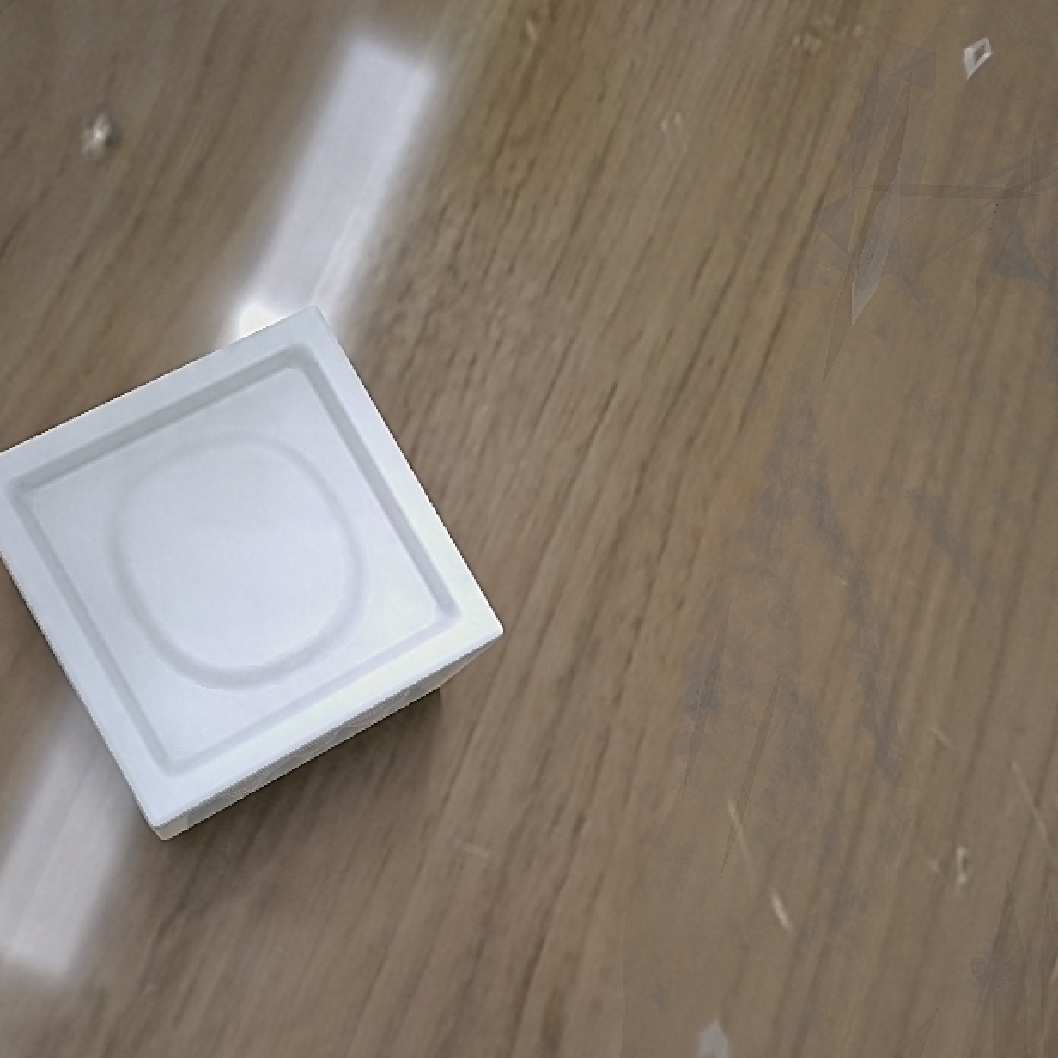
Q: The white cube at (243, 643): how wide in inches? Roughly is fine. Tell me briefly.
A: To fit around the white cube at (243, 643), the fingers should spread 2 inches.
